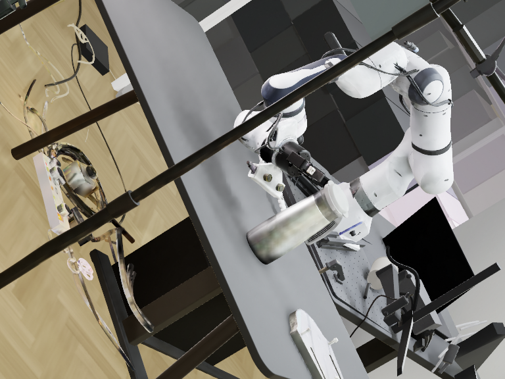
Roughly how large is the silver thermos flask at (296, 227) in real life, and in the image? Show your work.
True size ≈ 21.7 cm
Edge pixels: (253, 251), (331, 208)
Apparent size = sqrt((331 - 253)^2 + (251 - 208)^2) = 89 px
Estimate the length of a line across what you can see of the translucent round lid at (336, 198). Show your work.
True size ≈ 9.5 cm
Edge pixels: (328, 182), (346, 217)
Apparent size = sqrt((346 - 328)^2 + (217 - 182)^2) = 39 px
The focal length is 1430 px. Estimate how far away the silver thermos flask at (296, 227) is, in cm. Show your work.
Distance = focal length * true size / apparent size = 1430 * 21.7 / 89 = 348.7 cm
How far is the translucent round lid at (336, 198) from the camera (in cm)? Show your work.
Distance = focal length * true size / apparent size = 1430 * 9.5 / 39 = 348.3 cm
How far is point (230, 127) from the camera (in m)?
3.864
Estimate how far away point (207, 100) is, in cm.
381.6
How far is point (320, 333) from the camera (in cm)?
346.7
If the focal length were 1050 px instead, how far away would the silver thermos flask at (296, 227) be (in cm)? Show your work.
Distance = focal length * true size / apparent size = 1050 * 21.7 / 89 = 256.0 cm
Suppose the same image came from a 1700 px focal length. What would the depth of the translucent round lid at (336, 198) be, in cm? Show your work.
Distance = focal length * true size / apparent size = 1700 * 9.5 / 39 = 414.1 cm
